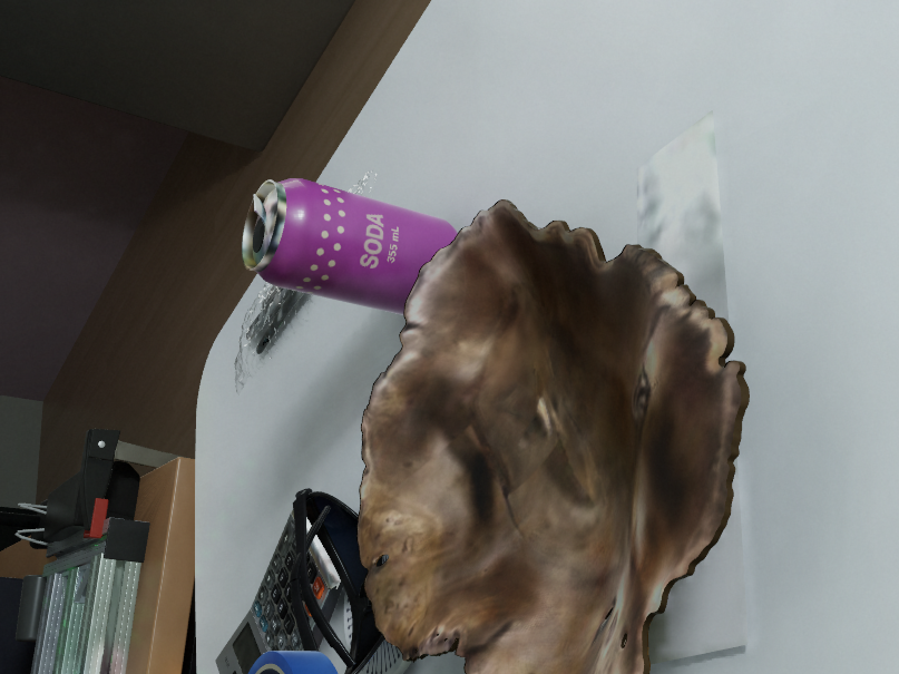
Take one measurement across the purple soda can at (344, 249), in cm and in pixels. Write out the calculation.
True size ≈ 6.5 cm
Endpoints: (331, 298), (360, 195)
Apparent size = √((360 - 331)² + (298 - 195)²) = 107 px
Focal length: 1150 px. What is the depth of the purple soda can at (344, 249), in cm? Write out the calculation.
Distance = focal length × true size / apparent size = 1150 × 6.5 / 107 = 69.9 cm
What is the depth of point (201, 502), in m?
1.050
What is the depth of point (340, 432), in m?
0.829
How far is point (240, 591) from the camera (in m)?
0.931
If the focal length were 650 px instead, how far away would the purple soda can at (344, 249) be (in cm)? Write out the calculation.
Distance = focal length × true size / apparent size = 650 × 6.5 / 107 = 39.5 cm
